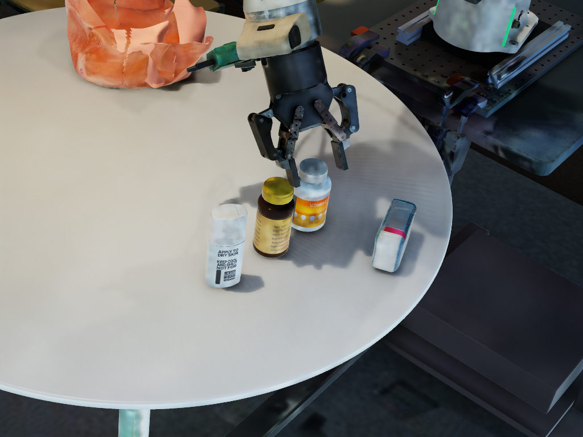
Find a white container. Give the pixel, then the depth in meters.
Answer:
(217, 263), 1.314 meters

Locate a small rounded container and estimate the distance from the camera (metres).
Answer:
(398,234), 1.371 metres

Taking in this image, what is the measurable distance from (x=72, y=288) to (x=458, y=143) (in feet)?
2.467

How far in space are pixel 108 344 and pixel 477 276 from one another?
161.0 cm

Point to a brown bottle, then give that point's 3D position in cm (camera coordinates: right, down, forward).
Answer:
[269,226], at (-2.9, 1.0, 135.8)

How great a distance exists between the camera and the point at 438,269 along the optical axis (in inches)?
55.94

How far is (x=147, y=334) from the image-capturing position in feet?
4.163

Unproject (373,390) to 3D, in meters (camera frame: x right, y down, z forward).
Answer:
(0.211, 0.439, 2.656)

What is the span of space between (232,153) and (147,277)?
0.295m

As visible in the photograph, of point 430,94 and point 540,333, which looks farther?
point 540,333

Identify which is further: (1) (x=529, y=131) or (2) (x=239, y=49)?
(1) (x=529, y=131)

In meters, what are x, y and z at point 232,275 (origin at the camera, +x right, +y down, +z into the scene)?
(-0.076, 0.074, 1.335)

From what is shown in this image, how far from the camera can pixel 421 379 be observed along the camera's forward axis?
2.706 meters

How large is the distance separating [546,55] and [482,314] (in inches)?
32.91

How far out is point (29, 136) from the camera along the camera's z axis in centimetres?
153.8

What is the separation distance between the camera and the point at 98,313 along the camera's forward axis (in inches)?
50.61

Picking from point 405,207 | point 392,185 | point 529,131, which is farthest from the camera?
point 529,131

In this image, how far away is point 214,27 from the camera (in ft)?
6.013

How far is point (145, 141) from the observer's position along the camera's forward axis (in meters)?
1.560

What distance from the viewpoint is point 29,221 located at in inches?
55.07
